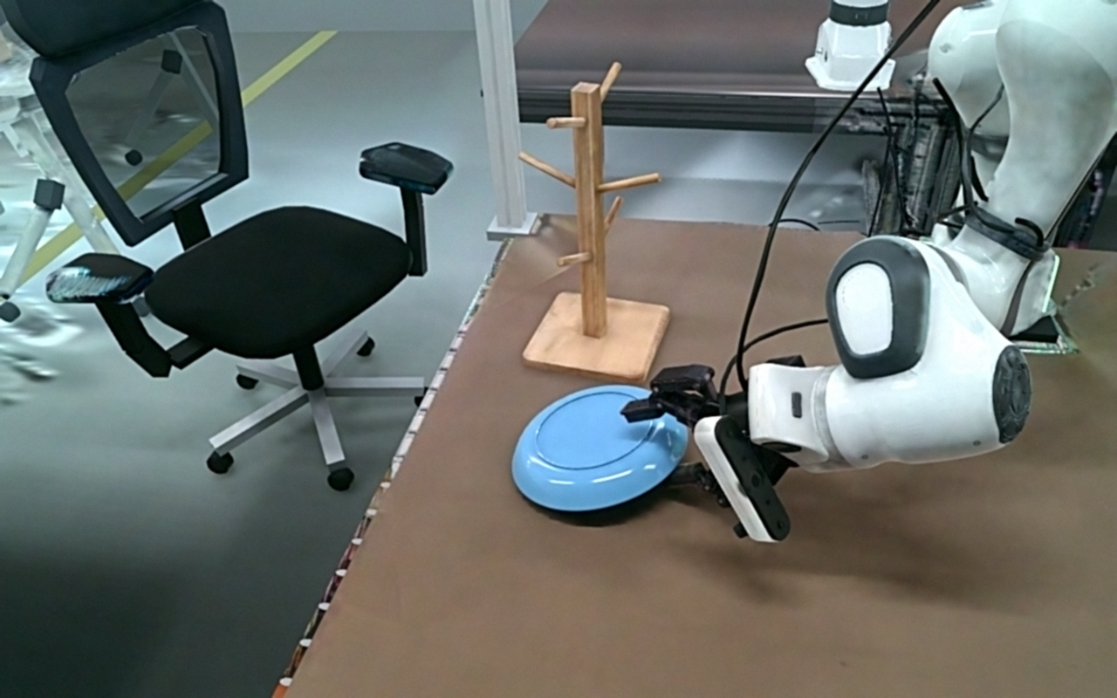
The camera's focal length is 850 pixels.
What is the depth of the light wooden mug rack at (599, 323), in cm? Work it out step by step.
Physical size ~ 35.3 cm
Opposite edges: (590, 83), (597, 379)
Apparent size = sqrt((597 - 590)**2 + (379 - 83)**2) = 296 px
Depth = focal length * physical size / apparent size = 850 * 35.3 / 296 = 101.4 cm
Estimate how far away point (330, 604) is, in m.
0.81
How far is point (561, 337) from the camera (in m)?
1.11
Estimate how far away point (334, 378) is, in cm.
213.2
